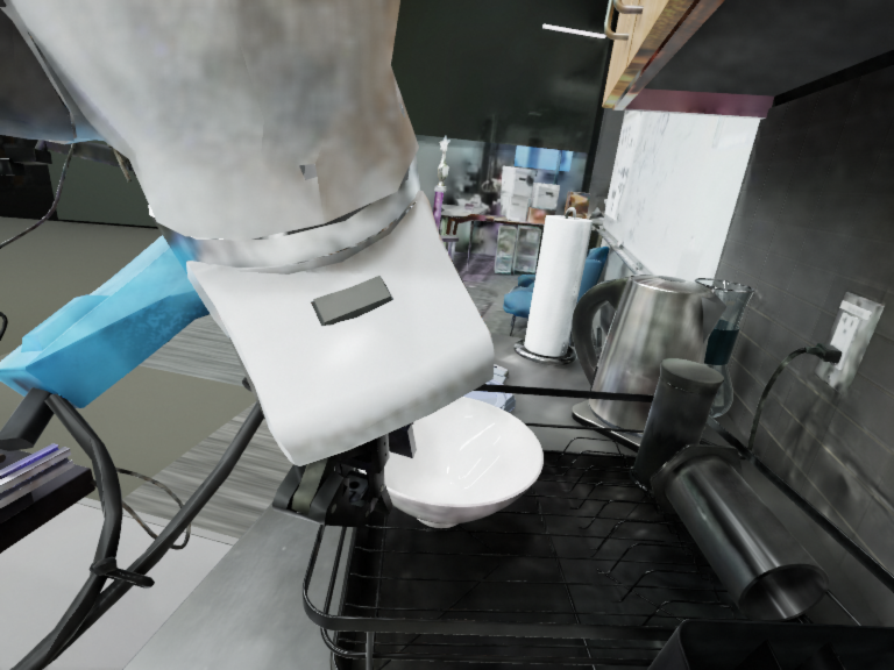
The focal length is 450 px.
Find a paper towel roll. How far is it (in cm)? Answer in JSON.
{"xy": [566, 257], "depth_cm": 89.1}
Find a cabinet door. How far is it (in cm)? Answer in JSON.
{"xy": [659, 25], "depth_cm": 42.8}
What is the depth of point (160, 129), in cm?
10.6
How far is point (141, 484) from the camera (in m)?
1.735
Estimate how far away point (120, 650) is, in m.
1.163
